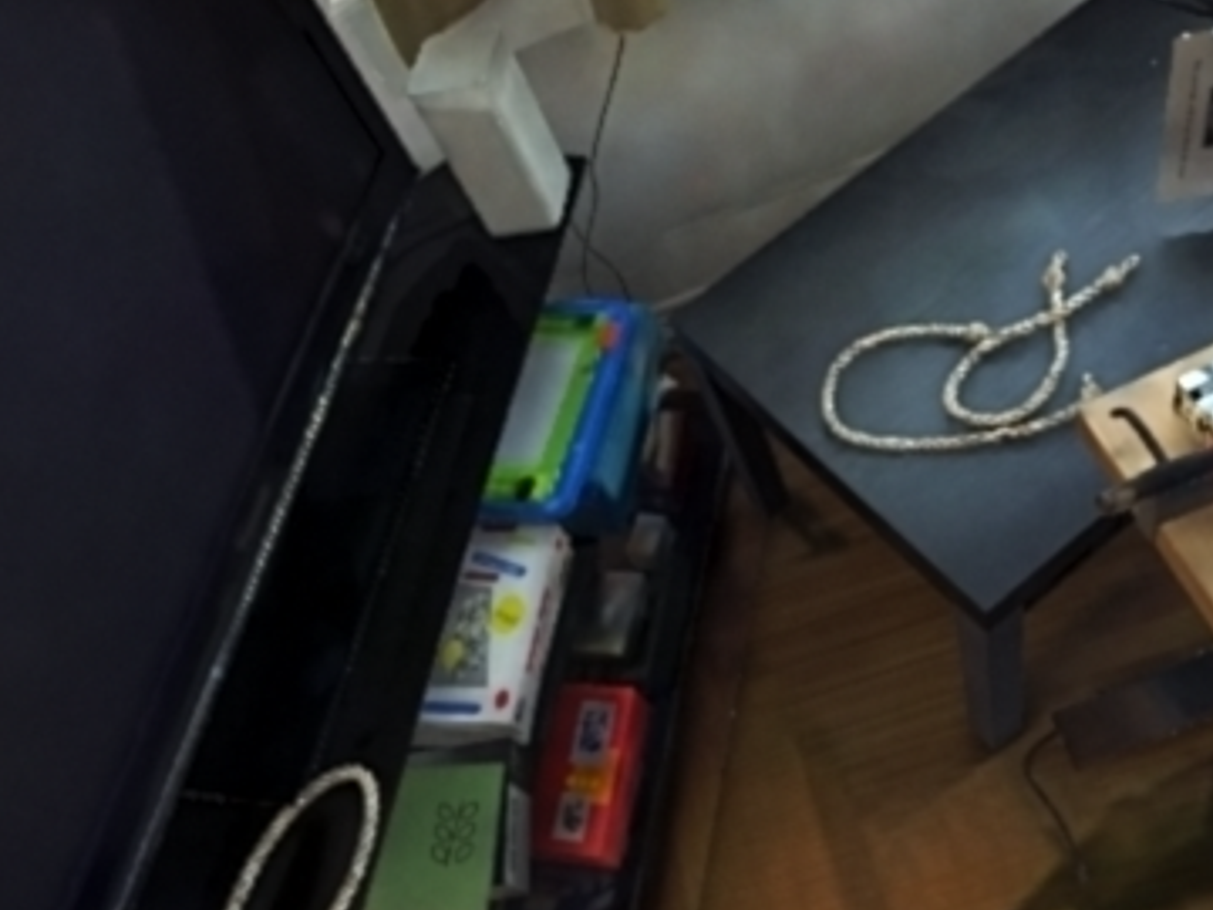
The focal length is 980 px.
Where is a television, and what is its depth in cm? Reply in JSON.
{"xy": [28, 240], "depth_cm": 73.3}
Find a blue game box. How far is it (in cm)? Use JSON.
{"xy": [611, 460], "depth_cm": 123.5}
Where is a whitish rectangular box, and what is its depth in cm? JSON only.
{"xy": [513, 160], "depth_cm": 112.1}
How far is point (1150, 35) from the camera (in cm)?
124.1
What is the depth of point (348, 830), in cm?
89.1
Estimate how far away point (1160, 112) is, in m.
1.176
